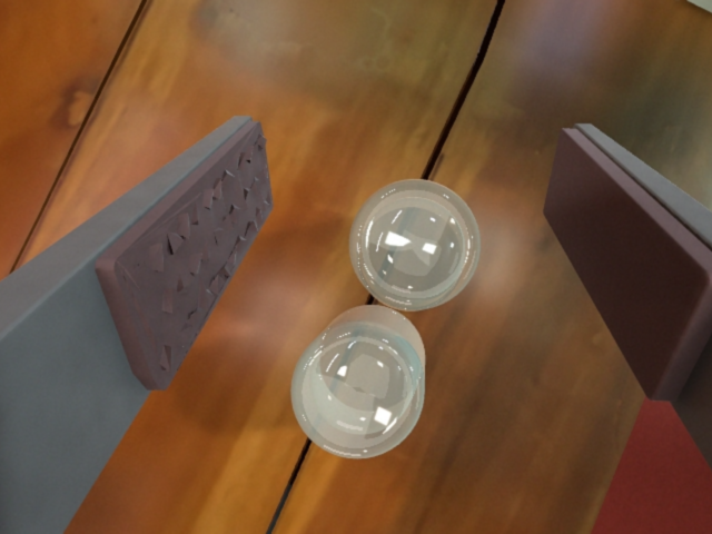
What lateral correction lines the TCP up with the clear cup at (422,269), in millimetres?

4 mm right

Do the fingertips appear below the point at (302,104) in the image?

yes

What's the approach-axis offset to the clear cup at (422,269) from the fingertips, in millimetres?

about 25 mm

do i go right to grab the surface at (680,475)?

yes

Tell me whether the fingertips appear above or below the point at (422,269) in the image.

above

